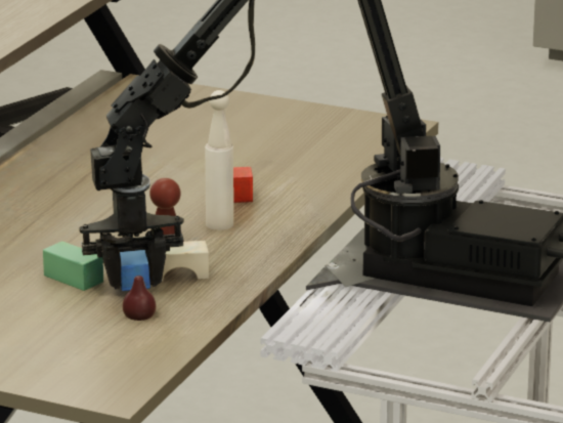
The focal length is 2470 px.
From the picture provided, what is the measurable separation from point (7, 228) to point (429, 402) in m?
0.536

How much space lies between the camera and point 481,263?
242.0 cm

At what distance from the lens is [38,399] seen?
224.7 centimetres

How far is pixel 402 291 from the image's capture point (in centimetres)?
245.1

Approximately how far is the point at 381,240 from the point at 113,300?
273 millimetres

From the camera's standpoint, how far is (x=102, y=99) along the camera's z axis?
2950 mm

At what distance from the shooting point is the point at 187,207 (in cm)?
265.4

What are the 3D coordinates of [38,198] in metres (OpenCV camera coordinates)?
(-0.263, -0.014, 2.675)

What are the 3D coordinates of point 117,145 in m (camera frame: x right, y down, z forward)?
(-0.158, -0.063, 2.369)

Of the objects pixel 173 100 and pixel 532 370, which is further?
pixel 532 370

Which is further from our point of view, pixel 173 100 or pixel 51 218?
pixel 51 218

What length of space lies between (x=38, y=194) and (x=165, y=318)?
0.342 metres

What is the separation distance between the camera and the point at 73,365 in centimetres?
231.0

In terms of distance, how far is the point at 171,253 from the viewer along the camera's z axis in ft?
8.112

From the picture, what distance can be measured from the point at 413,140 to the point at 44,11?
595 mm

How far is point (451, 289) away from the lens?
2446 millimetres

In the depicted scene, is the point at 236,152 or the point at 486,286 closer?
the point at 486,286
